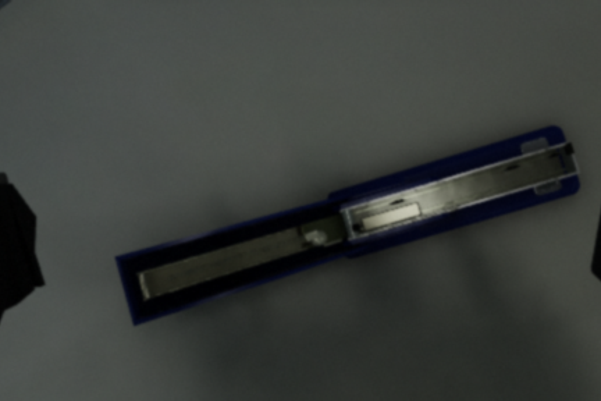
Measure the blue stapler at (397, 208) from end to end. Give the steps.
Actual size ~ 22.3 cm
Endpoints: (123, 291), (574, 156)
Apparent size = sqrt((574 - 123)**2 + (291 - 156)**2) = 471 px
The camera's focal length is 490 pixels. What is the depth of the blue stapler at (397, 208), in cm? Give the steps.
Distance = focal length * actual size / apparent size = 490 * 22.3 / 471 = 23.2 cm
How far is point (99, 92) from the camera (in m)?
0.27
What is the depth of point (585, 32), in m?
0.25
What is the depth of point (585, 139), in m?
0.25
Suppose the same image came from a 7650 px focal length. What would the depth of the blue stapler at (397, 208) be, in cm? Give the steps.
Distance = focal length * actual size / apparent size = 7650 * 22.3 / 471 = 362.2 cm
